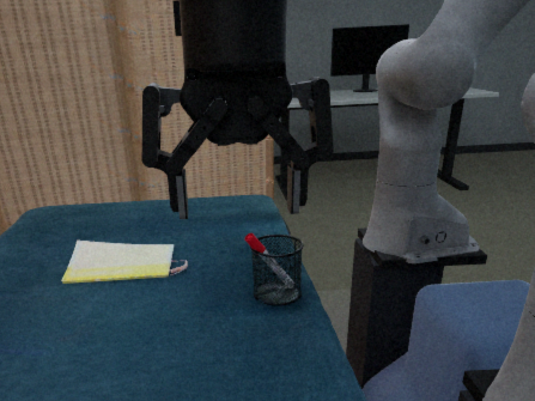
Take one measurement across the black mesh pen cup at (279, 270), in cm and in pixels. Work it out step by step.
Actual size ≈ 8.3 cm
Endpoints: (252, 270), (301, 270)
Size in the image = 301 - 252 = 49 px
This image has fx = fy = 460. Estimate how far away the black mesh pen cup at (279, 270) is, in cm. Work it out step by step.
Distance = focal length × actual size / size in the image = 460 × 8.3 / 49 = 77.9 cm
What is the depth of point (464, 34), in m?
0.716
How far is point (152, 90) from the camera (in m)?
0.330
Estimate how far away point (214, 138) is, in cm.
34.8
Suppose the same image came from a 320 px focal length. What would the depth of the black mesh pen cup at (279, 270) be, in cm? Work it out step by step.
Distance = focal length × actual size / size in the image = 320 × 8.3 / 49 = 54.2 cm
